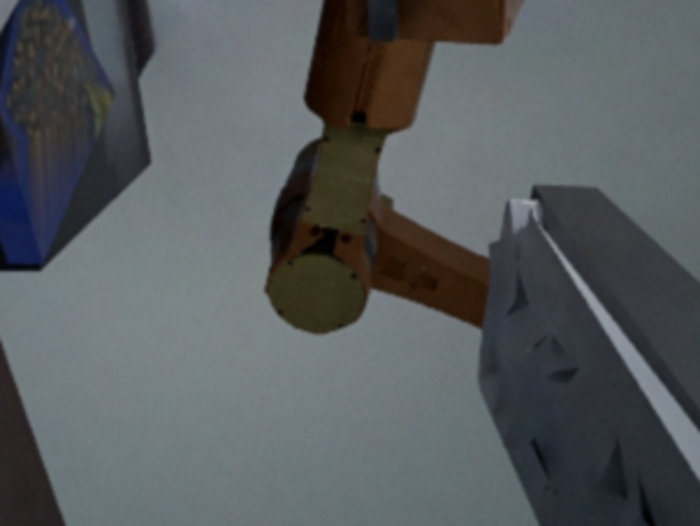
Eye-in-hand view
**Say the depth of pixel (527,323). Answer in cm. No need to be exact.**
about 7 cm

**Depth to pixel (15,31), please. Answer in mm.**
about 1069 mm

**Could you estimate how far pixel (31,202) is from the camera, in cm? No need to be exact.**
about 114 cm

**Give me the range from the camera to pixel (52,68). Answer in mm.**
about 1186 mm

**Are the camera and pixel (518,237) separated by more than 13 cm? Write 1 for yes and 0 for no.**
0

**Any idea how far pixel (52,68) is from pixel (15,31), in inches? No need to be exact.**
about 5 in

